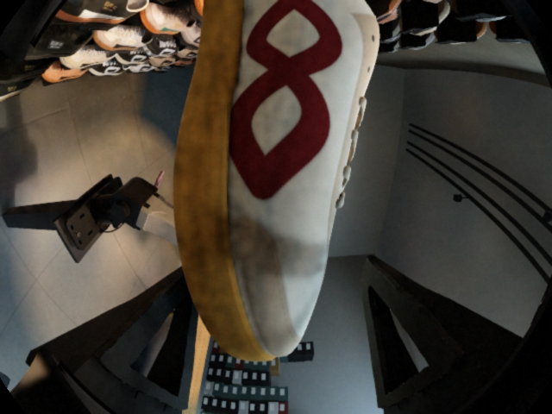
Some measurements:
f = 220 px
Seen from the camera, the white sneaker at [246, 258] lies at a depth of 62 mm.
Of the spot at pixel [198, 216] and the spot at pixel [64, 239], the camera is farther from the spot at pixel [64, 239].
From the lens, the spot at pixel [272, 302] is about 65 mm away.
